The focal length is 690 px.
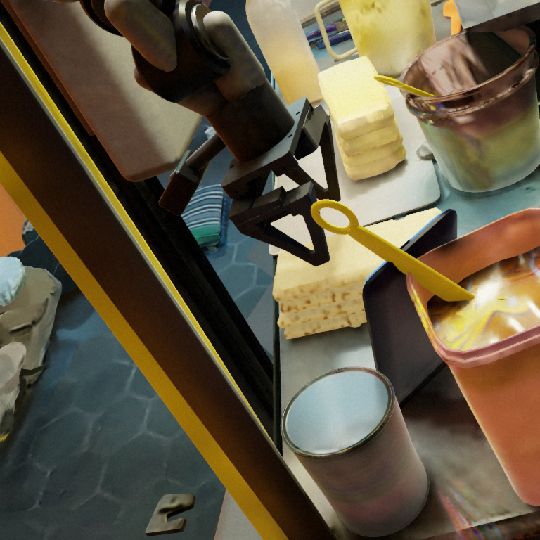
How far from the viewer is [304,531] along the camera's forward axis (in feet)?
1.378

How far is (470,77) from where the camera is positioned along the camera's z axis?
0.728 m

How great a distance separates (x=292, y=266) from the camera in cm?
63.5

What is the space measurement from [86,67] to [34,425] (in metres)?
1.690

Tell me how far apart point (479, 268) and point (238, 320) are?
0.832 meters

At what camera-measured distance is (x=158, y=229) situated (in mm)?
1040

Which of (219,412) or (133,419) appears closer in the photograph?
(219,412)

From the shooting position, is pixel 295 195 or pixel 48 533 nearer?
pixel 295 195

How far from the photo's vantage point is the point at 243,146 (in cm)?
53.4

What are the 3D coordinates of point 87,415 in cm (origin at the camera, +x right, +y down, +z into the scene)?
(-57.4, 45.9, 215.5)

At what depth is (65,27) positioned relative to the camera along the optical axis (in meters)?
0.802

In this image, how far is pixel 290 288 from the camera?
61.1 centimetres

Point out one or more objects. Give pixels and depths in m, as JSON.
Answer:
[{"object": "metal can", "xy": [382, 463], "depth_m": 0.407}, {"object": "yellow spatula", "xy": [400, 258], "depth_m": 0.398}, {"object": "yellow block", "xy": [358, 143], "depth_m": 0.759}]

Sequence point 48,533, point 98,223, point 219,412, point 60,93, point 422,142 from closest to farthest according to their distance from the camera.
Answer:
1. point 98,223
2. point 219,412
3. point 422,142
4. point 60,93
5. point 48,533

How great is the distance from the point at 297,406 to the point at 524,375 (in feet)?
0.477

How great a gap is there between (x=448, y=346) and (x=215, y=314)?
78.5 centimetres

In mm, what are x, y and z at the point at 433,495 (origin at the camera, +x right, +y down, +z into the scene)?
(111, 152, 464)

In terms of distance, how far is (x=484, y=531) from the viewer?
422 millimetres
